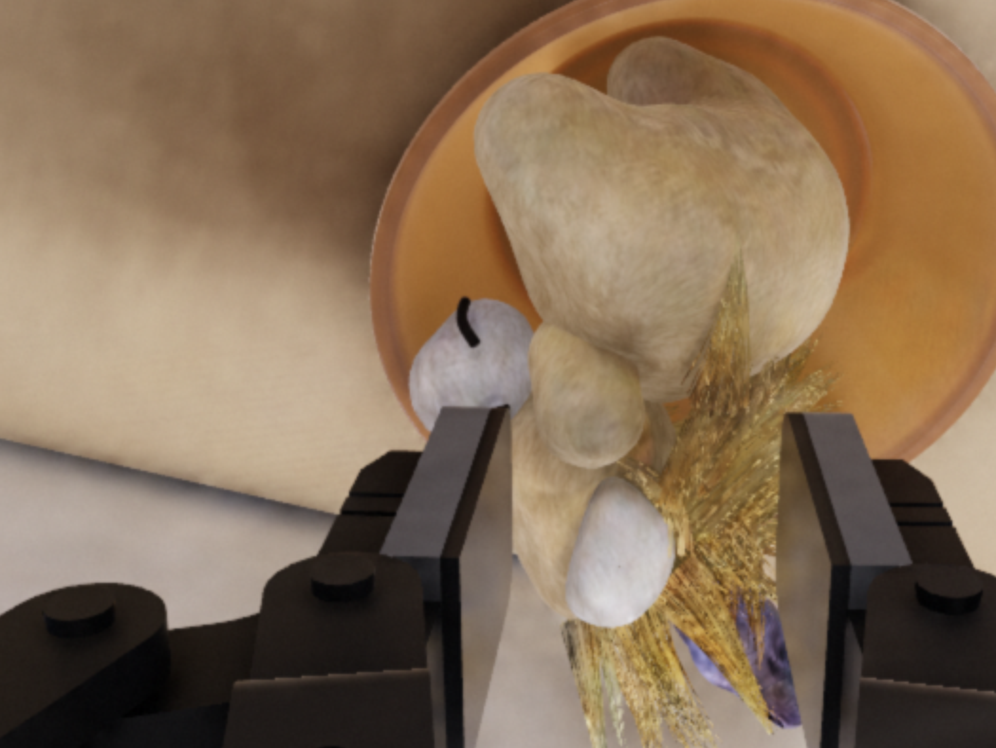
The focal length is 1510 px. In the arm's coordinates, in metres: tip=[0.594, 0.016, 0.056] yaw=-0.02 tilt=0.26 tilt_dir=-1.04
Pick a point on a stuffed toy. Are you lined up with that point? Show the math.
Stuffed toy: at (721, 207)
Going straight down, the gripper lands at: (616, 391)
Error right in the image ≈ 0.009 m
Error up in the image ≈ 0.028 m
Image right, in the arm's axes = (cos(yaw), sin(yaw)) = (cos(-0.02), sin(-0.02)) = (1.000, -0.020)
Image up, in the arm's axes = (-sin(yaw), cos(yaw)) = (0.020, 1.000)
Move = error right · image right + error up · image up = 0.009 · (1.000, -0.020) + 0.028 · (0.020, 1.000) = (0.010, 0.028) m
Target = tip + move = (0.594, 0.016) + (0.010, 0.028) = (0.604, 0.044) m
Length of the move = √(0.010² + 0.028²) = 0.030 m
Lined up (within 0.02 m)? 0.030 ≥ 0.02, so no
